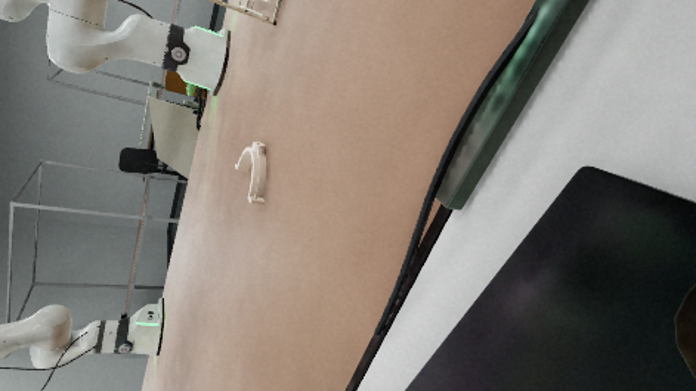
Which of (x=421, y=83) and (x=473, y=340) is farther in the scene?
(x=421, y=83)

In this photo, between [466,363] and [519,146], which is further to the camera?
[519,146]

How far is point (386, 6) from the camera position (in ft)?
1.16

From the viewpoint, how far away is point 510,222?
0.21 m

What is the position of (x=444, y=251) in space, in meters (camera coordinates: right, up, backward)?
(0.061, -0.036, -0.248)

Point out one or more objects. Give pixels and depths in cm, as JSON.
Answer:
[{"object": "small white pipe clamp", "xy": [259, 149], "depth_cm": 60.1}]

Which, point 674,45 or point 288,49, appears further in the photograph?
point 288,49

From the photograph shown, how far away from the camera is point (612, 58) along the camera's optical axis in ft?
0.58

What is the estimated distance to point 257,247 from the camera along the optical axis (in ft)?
1.89

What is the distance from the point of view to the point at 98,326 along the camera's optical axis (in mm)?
1330

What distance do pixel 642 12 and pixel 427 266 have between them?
6.74 inches

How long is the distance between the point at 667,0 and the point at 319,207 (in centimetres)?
30.9

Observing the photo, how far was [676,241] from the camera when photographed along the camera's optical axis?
11.7 cm

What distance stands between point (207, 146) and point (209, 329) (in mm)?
555

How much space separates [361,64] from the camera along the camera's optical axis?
377 millimetres

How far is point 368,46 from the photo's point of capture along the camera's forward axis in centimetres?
37.0

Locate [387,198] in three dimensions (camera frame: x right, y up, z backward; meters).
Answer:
(0.031, -0.003, -0.305)

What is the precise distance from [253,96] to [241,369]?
0.48m
